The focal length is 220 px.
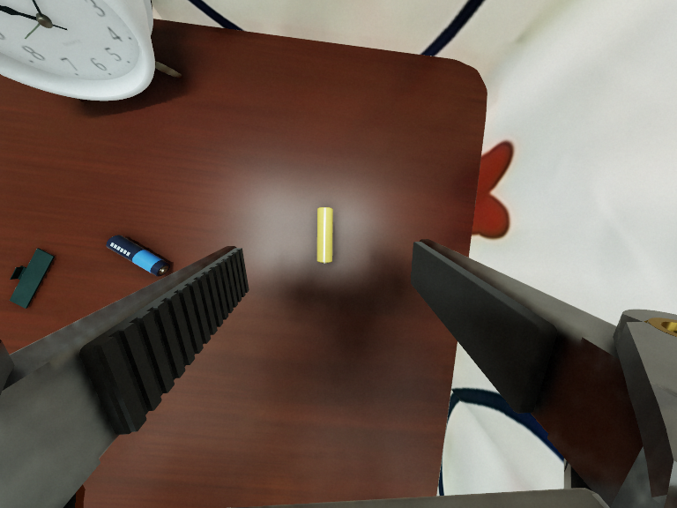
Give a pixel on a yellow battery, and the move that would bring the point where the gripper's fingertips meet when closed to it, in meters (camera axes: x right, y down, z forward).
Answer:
(322,246), offset (-0.010, -0.008, 0.083)

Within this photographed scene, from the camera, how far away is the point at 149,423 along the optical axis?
209 millimetres

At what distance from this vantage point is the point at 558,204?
14.5 cm

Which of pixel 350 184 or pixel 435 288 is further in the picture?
pixel 350 184

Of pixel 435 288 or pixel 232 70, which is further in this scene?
pixel 232 70

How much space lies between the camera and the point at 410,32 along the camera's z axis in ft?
0.624

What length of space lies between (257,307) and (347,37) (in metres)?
0.260

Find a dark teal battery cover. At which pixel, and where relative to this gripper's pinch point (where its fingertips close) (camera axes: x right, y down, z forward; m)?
[21,291], offset (-0.278, 0.032, 0.085)

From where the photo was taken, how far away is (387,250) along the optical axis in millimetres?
212

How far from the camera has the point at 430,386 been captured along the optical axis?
8.62 inches

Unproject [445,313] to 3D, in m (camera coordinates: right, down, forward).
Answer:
(0.034, 0.019, 0.071)

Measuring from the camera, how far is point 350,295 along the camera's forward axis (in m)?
0.212

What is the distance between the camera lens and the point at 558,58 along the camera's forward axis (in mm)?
154

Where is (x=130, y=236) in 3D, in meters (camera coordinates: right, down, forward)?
(-0.190, -0.016, 0.202)

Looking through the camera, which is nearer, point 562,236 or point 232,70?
point 562,236

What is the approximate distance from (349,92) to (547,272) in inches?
8.50

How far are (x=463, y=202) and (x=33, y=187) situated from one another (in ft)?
1.287

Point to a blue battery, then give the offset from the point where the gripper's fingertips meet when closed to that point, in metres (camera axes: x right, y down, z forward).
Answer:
(131, 251), offset (-0.172, -0.004, 0.077)

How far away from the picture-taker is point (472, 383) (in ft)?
0.642
